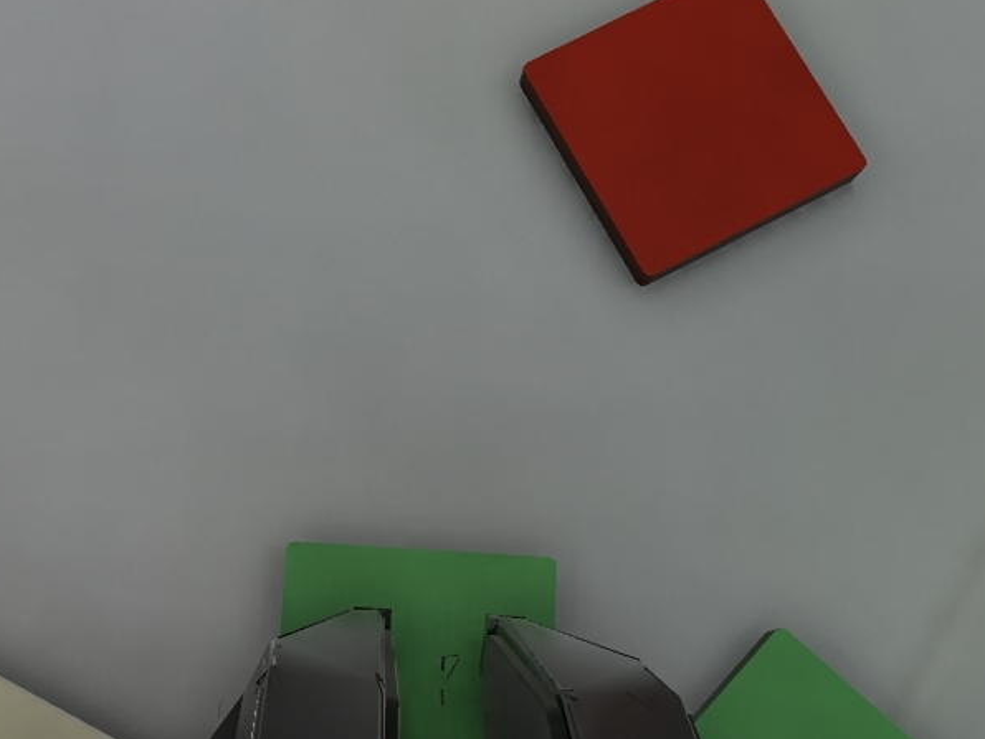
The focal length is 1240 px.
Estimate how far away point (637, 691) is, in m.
0.075
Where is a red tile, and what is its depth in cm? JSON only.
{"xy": [749, 126], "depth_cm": 12.0}
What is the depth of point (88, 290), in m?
0.121
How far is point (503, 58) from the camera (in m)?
0.125
